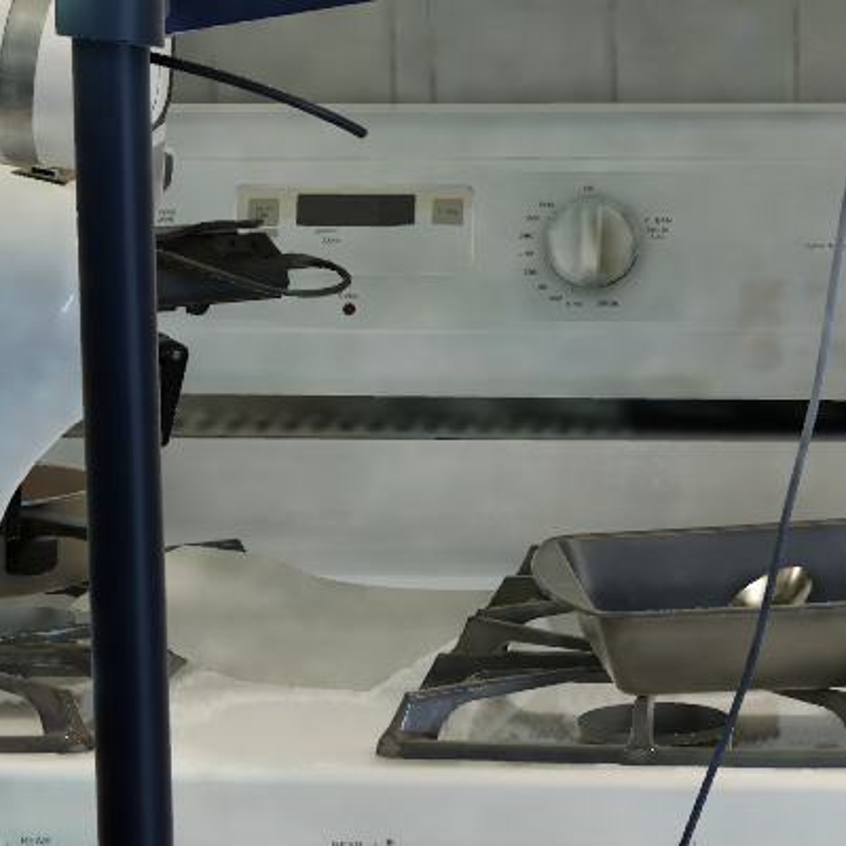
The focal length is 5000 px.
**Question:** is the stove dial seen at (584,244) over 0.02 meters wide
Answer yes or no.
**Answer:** Yes

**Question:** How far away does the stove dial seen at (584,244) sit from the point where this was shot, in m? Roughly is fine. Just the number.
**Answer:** 2.9

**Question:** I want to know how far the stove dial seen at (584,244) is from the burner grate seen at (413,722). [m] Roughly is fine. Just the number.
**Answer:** 0.5

